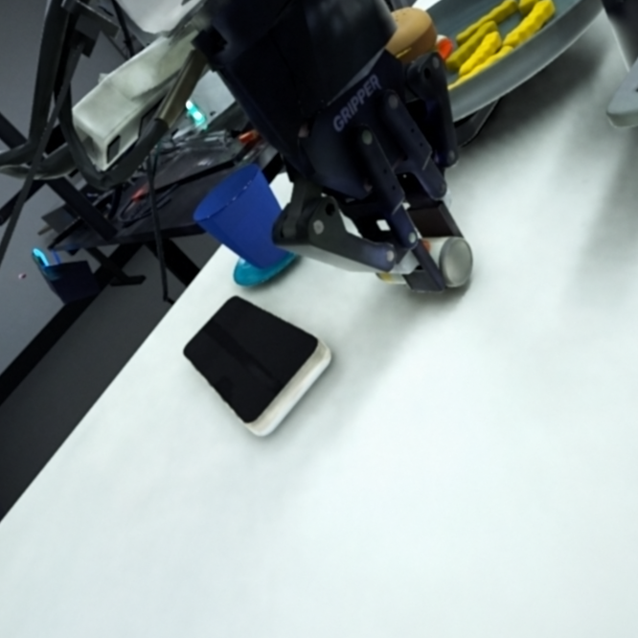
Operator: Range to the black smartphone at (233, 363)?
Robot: About 12.5 inches from the camera.
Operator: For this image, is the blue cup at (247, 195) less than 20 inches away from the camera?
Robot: yes
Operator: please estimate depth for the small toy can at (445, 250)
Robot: That's 9.6 inches.
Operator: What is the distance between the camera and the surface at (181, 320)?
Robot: 18.0 inches.
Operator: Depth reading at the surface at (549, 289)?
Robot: It's about 9.2 inches away.
